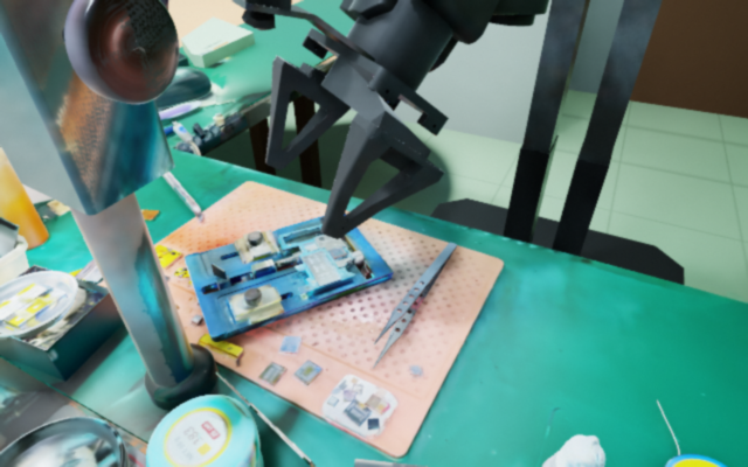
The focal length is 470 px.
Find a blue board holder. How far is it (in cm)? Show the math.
Position in the image: (286, 249)
Opposite edges: (197, 300), (366, 239)
Size in pixels = sqrt((366 - 197)^2 + (300 - 239)^2) = 180 px
Actual size ≈ 13.0 cm
Depth = focal length * actual size / size in pixels = 470 * 13.0 / 180 = 33.9 cm
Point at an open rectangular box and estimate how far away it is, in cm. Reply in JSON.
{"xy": [68, 343], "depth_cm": 27.8}
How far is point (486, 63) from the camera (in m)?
2.024
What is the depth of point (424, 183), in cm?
29.0
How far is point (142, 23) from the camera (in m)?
0.140
